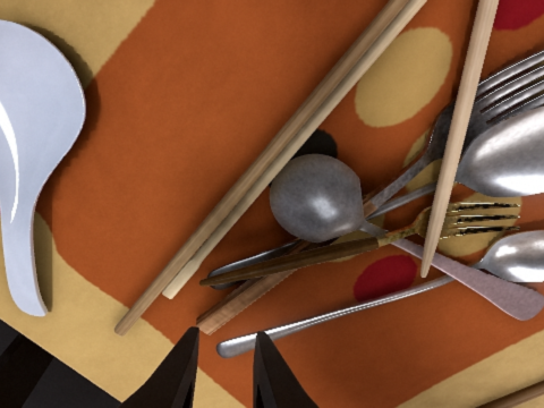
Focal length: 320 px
How far is the silver spoon seen at x=535, y=254 to point x=78, y=180? Give it in centimetres.
23.0
closer to camera: point x=122, y=325 or the pale chopstick seen at x=481, y=40?
pale chopstick seen at x=481, y=40
Work out whether the gold fork seen at x=423, y=223 or the white spoon seen at x=14, y=85 is the more distant one.
gold fork
Q: distance between the white spoon seen at x=14, y=85 and the gold fork seen at x=423, y=223? Give it in centimetres.
19.3
